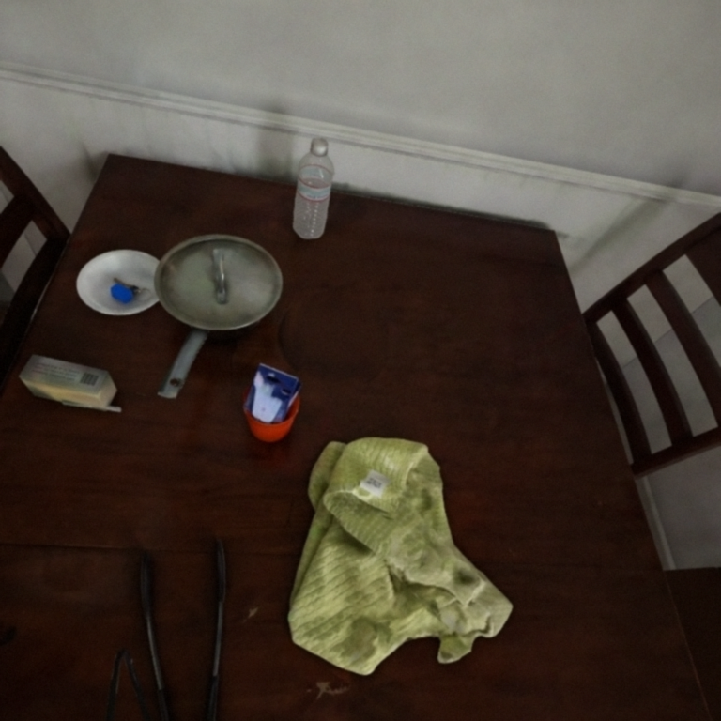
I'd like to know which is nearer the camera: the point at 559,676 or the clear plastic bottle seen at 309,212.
the point at 559,676
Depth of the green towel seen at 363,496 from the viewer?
643 millimetres
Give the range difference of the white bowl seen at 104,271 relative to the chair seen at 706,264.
-150 millimetres
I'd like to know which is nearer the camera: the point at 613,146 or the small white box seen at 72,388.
the small white box seen at 72,388
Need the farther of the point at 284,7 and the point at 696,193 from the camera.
the point at 696,193
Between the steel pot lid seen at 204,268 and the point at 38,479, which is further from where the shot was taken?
the steel pot lid seen at 204,268
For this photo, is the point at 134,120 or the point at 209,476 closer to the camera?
the point at 209,476
